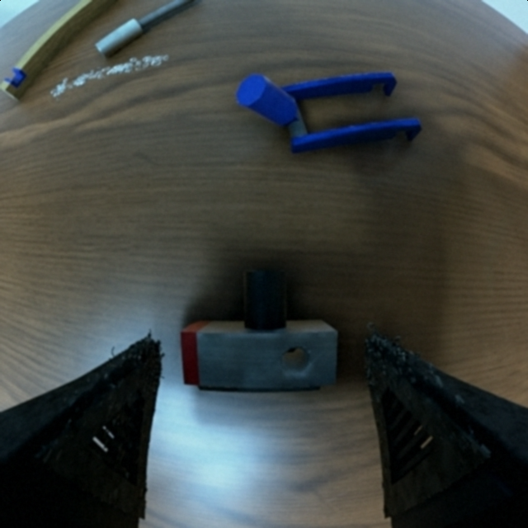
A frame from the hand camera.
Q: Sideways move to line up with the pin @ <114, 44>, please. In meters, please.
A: left 0.098 meters
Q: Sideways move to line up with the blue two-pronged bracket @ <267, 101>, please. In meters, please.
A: right 0.002 meters
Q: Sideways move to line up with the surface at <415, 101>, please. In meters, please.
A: right 0.086 meters
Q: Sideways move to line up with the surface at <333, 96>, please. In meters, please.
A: right 0.036 meters
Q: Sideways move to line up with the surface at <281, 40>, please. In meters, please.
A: right 0.011 meters
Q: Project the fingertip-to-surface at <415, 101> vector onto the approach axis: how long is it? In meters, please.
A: 0.074 meters
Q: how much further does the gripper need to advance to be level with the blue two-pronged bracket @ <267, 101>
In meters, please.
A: 0.034 meters
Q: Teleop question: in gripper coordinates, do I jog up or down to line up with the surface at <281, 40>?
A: up
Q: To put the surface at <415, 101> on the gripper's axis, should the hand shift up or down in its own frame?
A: up
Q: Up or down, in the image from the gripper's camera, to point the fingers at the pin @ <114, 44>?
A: up
